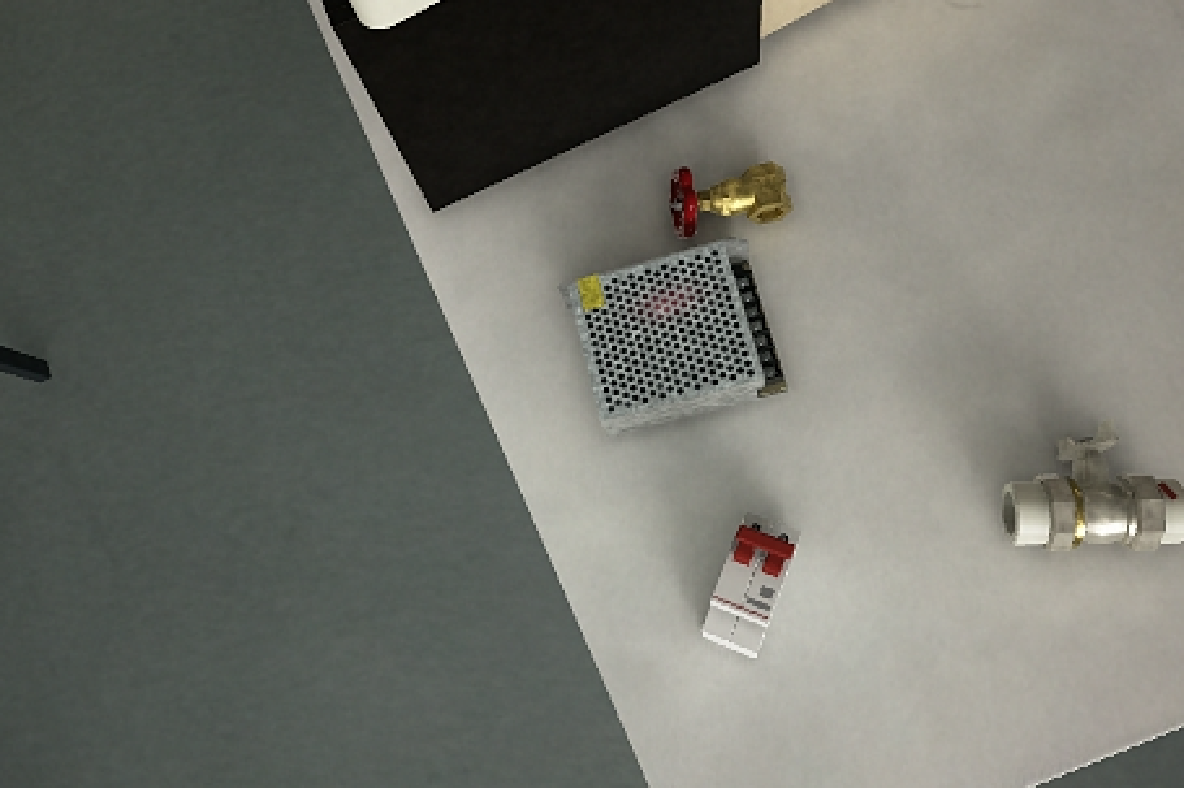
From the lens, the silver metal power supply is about 69.1 cm away.
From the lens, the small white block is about 61.0 cm away.
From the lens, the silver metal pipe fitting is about 58.3 cm away.
